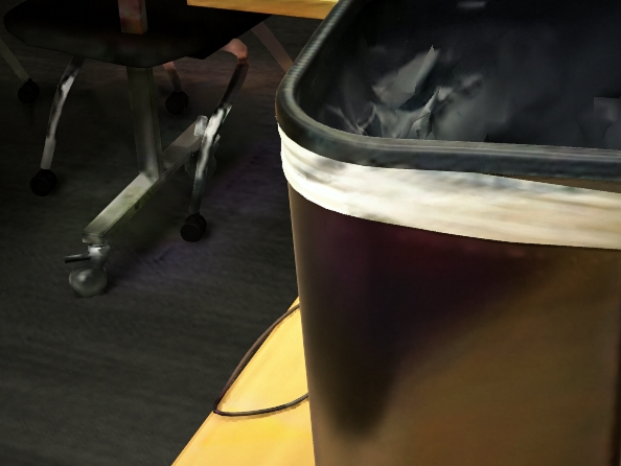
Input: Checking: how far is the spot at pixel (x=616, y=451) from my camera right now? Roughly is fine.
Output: Approximately 76 cm
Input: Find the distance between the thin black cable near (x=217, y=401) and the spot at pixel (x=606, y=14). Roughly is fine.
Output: Approximately 48 cm
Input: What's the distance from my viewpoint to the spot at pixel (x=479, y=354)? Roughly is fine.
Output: Approximately 75 cm
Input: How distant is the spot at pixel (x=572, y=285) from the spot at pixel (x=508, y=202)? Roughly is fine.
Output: Approximately 6 cm
